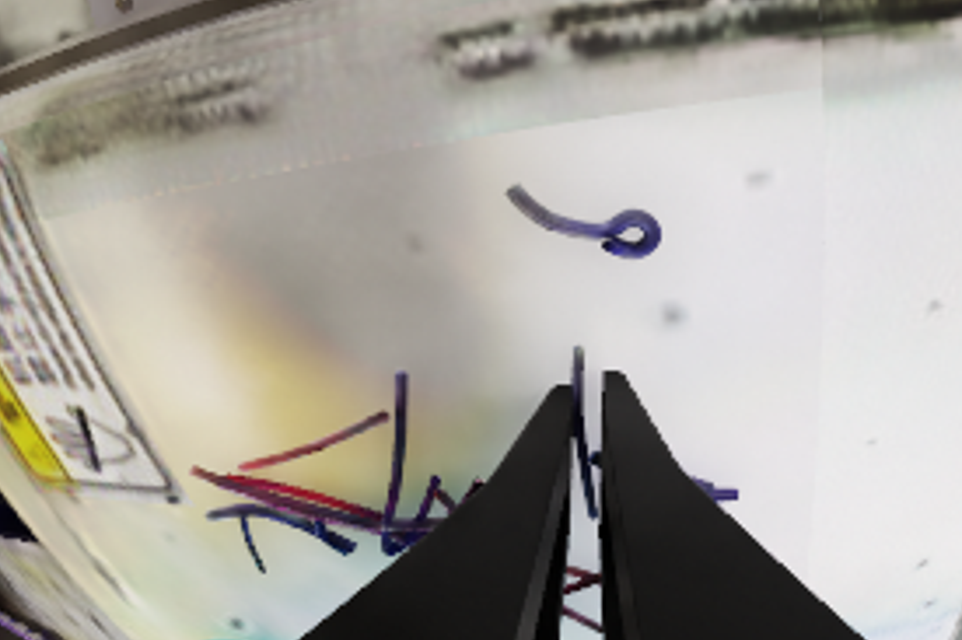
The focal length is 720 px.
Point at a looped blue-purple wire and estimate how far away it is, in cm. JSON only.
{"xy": [589, 232], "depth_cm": 9.5}
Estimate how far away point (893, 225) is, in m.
0.097
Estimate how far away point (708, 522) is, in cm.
6.3
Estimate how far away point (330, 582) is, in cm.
14.0
